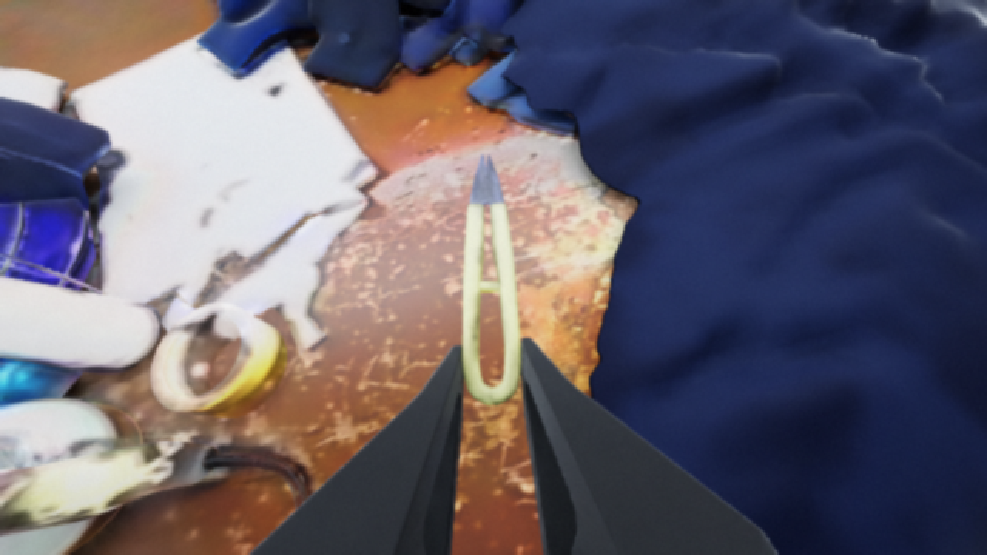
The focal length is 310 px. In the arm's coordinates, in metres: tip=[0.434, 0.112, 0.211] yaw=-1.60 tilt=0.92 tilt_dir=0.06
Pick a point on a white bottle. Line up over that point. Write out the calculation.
White bottle: pixel (70, 336)
Where the gripper would land: (511, 379)
Gap right in the image ~ -0.317 m
Gap up in the image ~ 0.037 m
Image right, in the arm's axes = (cos(yaw), sin(yaw)) = (cos(-1.60), sin(-1.60)) = (-0.029, -1.000)
Image up, in the arm's axes = (-sin(yaw), cos(yaw)) = (1.000, -0.029)
Move = gap right * image right + gap up * image up = -0.317 * (-0.029, -1.000) + 0.037 * (1.000, -0.029) = (0.046, 0.316) m
New position = tip + move = (0.434, 0.112) + (0.046, 0.316) = (0.480, 0.428) m
Length of the move = sqrt(0.046**2 + 0.316**2) = 0.319 m
Lined up to begin with (within 0.02 m)? 0.319 >= 0.02, so no
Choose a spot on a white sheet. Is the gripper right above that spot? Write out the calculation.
White sheet: pixel (208, 190)
Where the gripper would land: (511, 379)
Gap right in the image ~ -0.302 m
Gap up in the image ~ 0.195 m
Image right, in the arm's axes = (cos(yaw), sin(yaw)) = (cos(-1.60), sin(-1.60)) = (-0.029, -1.000)
Image up, in the arm's axes = (-sin(yaw), cos(yaw)) = (1.000, -0.029)
Move = gap right * image right + gap up * image up = -0.302 * (-0.029, -1.000) + 0.195 * (1.000, -0.029) = (0.204, 0.296) m
New position = tip + move = (0.434, 0.112) + (0.204, 0.296) = (0.638, 0.408) m
Length of the move = sqrt(0.204**2 + 0.296**2) = 0.359 m
Lined up (within 0.02 m)? 0.359 >= 0.02, so no
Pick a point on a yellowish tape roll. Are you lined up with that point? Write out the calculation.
Yellowish tape roll: pixel (187, 355)
Where the gripper would land: (511, 379)
Gap right in the image ~ -0.254 m
Gap up in the image ~ 0.026 m
Image right, in the arm's axes = (cos(yaw), sin(yaw)) = (cos(-1.60), sin(-1.60)) = (-0.029, -1.000)
Image up, in the arm's axes = (-sin(yaw), cos(yaw)) = (1.000, -0.029)
Move = gap right * image right + gap up * image up = -0.254 * (-0.029, -1.000) + 0.026 * (1.000, -0.029) = (0.033, 0.253) m
New position = tip + move = (0.434, 0.112) + (0.033, 0.253) = (0.467, 0.365) m
Length of the move = sqrt(0.033**2 + 0.253**2) = 0.255 m
Lined up (within 0.02 m)? 0.255 >= 0.02, so no
